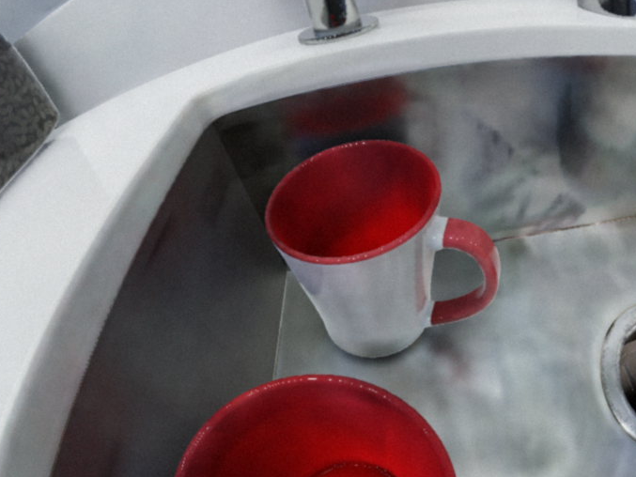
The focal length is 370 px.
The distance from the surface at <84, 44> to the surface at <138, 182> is 22.5 cm.
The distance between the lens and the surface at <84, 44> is 24.6 cm.
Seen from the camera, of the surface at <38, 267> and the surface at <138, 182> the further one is the surface at <138, 182>.
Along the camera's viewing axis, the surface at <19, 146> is 22.2 cm out.
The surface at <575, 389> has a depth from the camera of 18.2 cm.
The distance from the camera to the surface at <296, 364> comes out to 24.5 cm.
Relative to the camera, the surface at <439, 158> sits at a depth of 22.5 cm.
